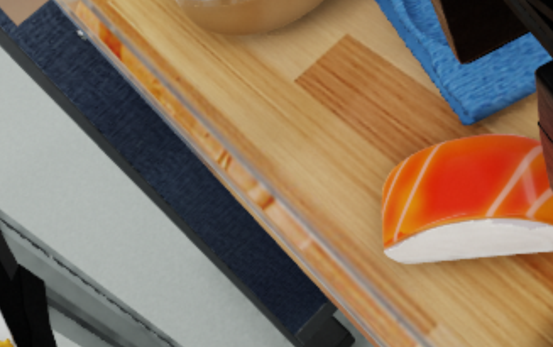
the point at (x=229, y=131) vs the point at (x=139, y=33), which is further away
point at (x=139, y=33)
How far does the camera sit from the point at (x=146, y=241)? (Unit: mm) Leave out the unit.
1007
What is the depth value of the point at (x=296, y=317)? (Unit: mm) Leave out the unit.
771
How far does the camera sit from the point at (x=325, y=4)? (Unit: mm) Leave out the unit.
326
